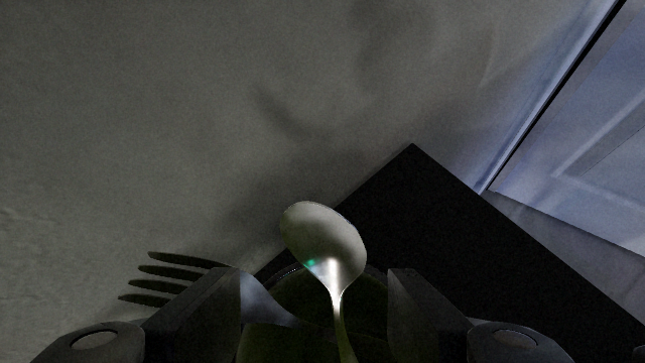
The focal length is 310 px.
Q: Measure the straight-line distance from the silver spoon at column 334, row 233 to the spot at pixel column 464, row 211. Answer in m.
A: about 0.168 m
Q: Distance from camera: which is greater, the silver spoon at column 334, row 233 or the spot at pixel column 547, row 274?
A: the spot at pixel column 547, row 274
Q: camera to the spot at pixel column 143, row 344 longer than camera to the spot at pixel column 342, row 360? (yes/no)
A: no
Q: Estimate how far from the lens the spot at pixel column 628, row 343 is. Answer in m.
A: about 0.199 m
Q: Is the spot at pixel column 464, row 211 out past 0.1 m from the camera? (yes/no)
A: yes
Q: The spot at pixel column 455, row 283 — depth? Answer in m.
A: about 0.232 m
